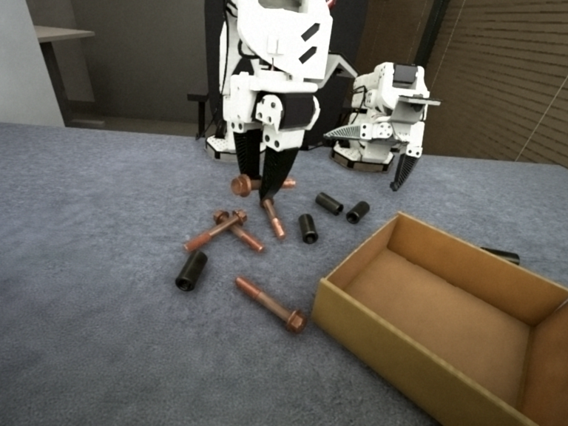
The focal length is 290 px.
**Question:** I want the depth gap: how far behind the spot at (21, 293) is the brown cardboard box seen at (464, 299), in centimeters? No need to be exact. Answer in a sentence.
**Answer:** With the spot at (21, 293) set to zero depth, the brown cardboard box seen at (464, 299) sits at 5 centimetres.

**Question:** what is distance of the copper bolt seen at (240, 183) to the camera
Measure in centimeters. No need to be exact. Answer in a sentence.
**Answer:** From the lens, the copper bolt seen at (240, 183) is about 24 centimetres away.

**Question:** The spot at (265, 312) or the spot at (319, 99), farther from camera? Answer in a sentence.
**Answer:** Measured from the camera, the farther of the spot at (265, 312) and the spot at (319, 99) is the spot at (319, 99).

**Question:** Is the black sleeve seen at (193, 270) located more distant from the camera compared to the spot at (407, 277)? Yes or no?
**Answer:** no

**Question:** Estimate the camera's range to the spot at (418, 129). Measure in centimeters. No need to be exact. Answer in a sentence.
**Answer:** The spot at (418, 129) lies at roughly 40 centimetres from the camera.

